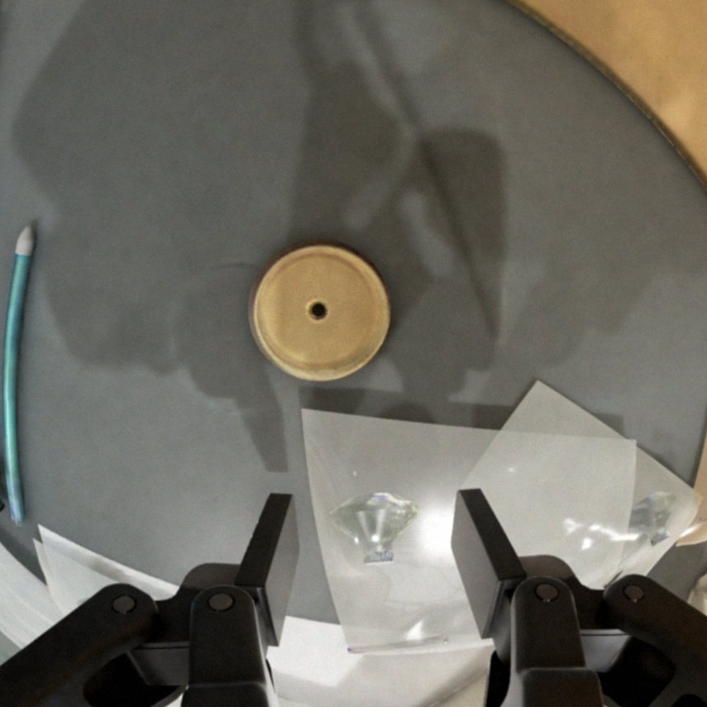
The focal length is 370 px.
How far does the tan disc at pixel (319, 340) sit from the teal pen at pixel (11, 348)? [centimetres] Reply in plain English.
The straight-line distance between the teal pen at pixel (11, 348) and the tan disc at pixel (319, 340) is 12.7 cm.
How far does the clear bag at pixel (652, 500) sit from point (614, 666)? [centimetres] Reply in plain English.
The straight-line distance between point (614, 666) and the clear bag at pixel (652, 500) is 8.8 cm.
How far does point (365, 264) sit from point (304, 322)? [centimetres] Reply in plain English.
The straight-line distance between point (304, 322) and point (365, 264) is 2.4 cm.
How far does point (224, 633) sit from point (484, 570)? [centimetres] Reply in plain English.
The straight-line distance between point (484, 570) and point (224, 633) is 5.5 cm.
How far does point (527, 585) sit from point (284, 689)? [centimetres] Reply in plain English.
The straight-line distance between point (284, 689) and point (527, 585) is 17.5 cm.
